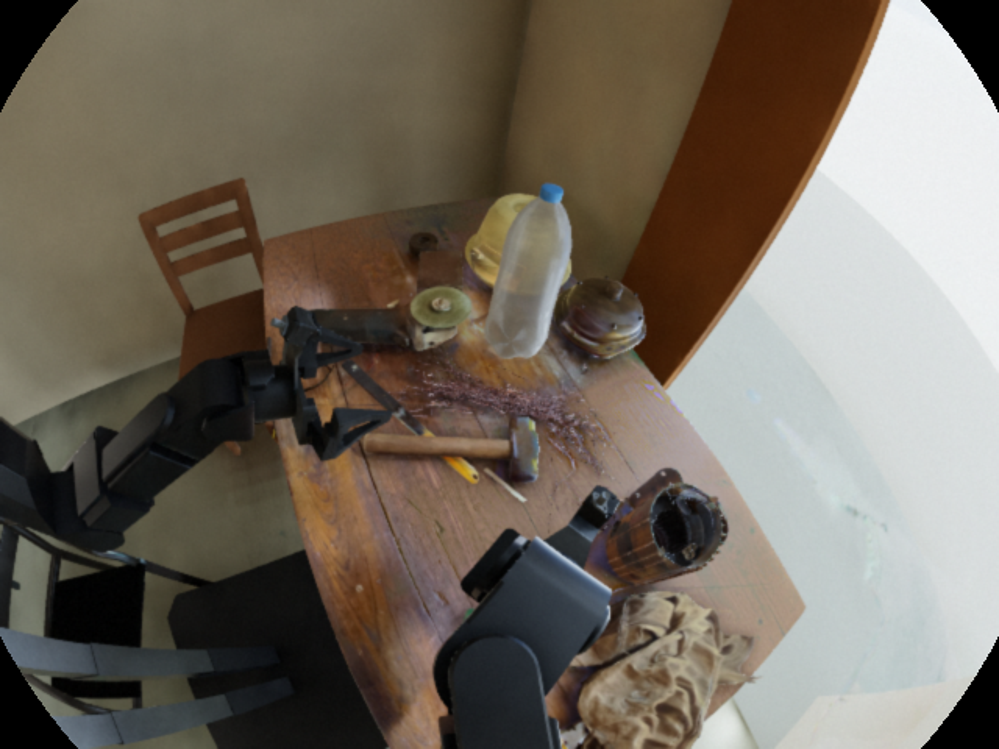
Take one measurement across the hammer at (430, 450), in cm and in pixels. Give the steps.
Actual size ≈ 26.1 cm
Opposite edges: (364, 450), (538, 450)
Size in pixels = 538 − 364 = 174 px
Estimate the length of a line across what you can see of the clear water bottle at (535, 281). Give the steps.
Actual size ≈ 10.0 cm
Opposite edges: (498, 271), (560, 288)
Size in pixels = √((560 − 498)² + (288 − 271)²) = 64 px
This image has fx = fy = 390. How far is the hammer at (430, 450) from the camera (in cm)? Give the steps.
Distance from the camera = focal length × actual size ÷ size in pixels = 390 × 26.1 ÷ 174 = 58.5 cm
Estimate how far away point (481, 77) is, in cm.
116.8
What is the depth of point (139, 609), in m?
0.554
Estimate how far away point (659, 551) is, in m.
0.396
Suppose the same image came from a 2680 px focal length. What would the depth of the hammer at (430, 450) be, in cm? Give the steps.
Distance from the camera = focal length × actual size ÷ size in pixels = 2680 × 26.1 ÷ 174 = 402.0 cm
